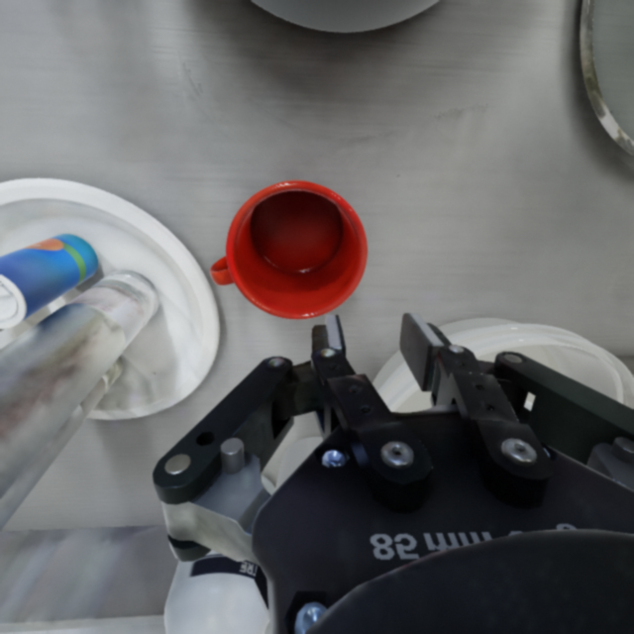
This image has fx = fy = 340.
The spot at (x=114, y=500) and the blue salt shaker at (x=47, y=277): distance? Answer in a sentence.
The spot at (x=114, y=500) and the blue salt shaker at (x=47, y=277) are 334 mm apart.
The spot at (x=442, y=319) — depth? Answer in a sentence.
From the lens, the spot at (x=442, y=319) is about 339 mm away.
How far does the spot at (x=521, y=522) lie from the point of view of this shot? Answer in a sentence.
The camera is separated from the spot at (x=521, y=522) by 66 mm.
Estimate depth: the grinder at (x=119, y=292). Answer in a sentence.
The grinder at (x=119, y=292) appears at a camera distance of 260 mm.
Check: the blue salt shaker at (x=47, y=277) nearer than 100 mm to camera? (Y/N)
N.
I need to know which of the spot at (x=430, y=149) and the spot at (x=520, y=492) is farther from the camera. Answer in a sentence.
Comparing the spot at (x=430, y=149) with the spot at (x=520, y=492), the object at greater depth is the spot at (x=430, y=149).
